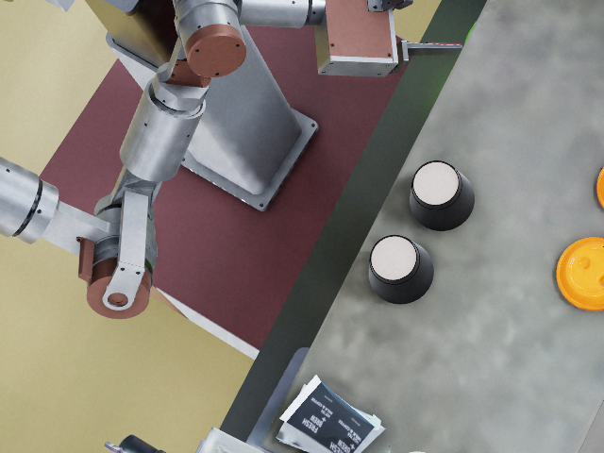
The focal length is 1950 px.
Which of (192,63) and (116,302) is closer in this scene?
(192,63)

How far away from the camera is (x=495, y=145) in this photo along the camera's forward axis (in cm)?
242.3

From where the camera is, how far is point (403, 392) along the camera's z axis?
7.748 ft

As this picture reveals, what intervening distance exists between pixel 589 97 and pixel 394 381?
1.406 feet

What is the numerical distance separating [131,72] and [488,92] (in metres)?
0.633

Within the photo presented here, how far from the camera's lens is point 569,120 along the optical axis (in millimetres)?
2415

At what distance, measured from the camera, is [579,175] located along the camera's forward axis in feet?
7.856

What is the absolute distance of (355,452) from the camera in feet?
7.626

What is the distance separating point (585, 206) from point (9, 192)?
69.9cm

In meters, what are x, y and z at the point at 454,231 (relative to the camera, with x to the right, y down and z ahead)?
(0.188, 0.006, 2.403)

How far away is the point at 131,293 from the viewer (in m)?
2.261

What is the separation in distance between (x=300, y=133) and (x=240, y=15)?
1088 mm

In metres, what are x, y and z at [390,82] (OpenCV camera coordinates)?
(0.148, -0.242, 3.274)

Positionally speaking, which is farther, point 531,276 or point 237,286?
point 237,286

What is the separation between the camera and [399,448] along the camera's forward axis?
234.4 cm

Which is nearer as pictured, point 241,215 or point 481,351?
point 481,351

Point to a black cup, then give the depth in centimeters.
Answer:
[453, 197], 233.9 centimeters

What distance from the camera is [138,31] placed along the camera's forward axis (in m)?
2.580
